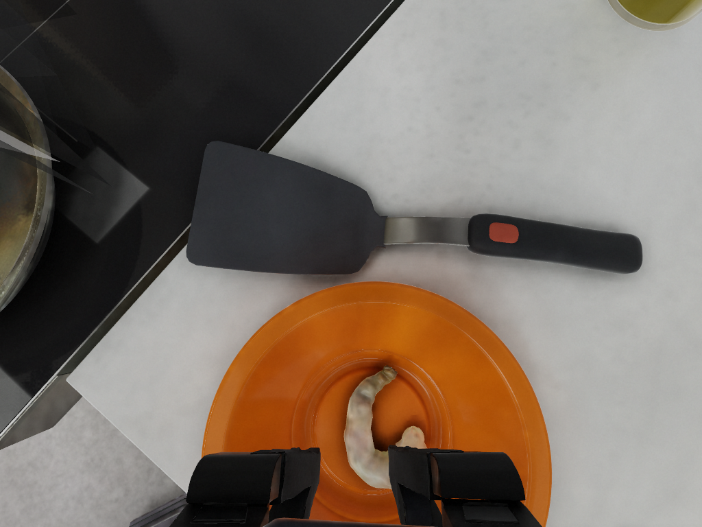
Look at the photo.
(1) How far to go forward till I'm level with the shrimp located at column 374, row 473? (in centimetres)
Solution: 3.5
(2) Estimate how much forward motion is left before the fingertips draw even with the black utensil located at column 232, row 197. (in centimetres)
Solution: 2.6
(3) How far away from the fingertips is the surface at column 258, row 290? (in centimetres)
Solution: 11.4
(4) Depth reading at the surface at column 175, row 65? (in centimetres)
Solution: 23.3
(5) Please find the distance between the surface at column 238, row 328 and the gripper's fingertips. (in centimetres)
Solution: 10.6
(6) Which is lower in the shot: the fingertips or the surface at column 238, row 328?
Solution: the fingertips
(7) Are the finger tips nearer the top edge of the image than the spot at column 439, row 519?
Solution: yes
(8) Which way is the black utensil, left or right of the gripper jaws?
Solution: left
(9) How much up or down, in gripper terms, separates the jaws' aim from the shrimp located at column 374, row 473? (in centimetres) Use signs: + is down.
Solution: 2.5
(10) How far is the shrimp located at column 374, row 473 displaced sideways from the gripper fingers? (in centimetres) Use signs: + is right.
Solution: 1.2
